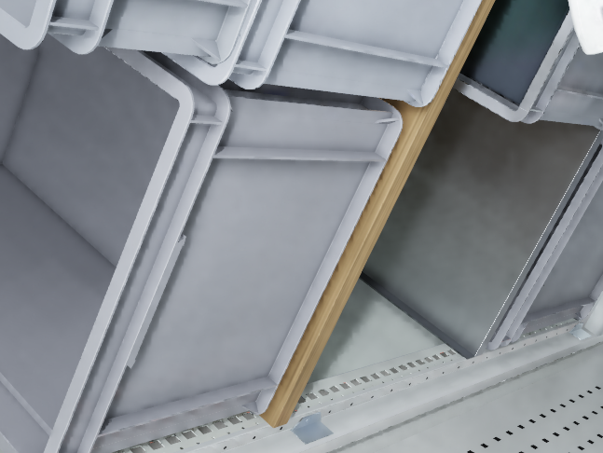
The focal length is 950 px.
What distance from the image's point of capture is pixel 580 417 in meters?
1.42

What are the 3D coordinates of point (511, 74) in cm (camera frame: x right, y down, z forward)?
(25.2, -18.3, 113.7)

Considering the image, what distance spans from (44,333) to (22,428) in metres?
0.16

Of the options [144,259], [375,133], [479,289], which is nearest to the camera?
[144,259]

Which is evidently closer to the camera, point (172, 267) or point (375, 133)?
point (172, 267)

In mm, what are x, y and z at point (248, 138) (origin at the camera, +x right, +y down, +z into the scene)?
(-46, -76, 815)

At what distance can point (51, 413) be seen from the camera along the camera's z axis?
926mm

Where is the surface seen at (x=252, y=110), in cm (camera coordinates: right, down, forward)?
(-4.2, -9.8, 79.8)

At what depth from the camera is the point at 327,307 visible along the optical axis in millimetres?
1053

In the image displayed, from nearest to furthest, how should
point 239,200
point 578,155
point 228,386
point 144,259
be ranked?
point 144,259
point 239,200
point 228,386
point 578,155

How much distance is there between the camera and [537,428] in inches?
52.59

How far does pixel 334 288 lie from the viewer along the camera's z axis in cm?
104.6

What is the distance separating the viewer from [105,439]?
2.986 ft

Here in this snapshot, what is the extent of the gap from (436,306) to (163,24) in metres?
1.01

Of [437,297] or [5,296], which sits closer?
[5,296]

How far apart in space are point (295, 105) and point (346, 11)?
3.85 inches

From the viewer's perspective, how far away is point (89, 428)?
867 mm

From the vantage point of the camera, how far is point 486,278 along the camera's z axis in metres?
1.51

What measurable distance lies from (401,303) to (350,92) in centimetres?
78.8

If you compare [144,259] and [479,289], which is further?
[479,289]

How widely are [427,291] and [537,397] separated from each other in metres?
0.25

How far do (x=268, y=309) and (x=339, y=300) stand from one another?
92 mm

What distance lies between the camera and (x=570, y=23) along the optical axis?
1.07 meters
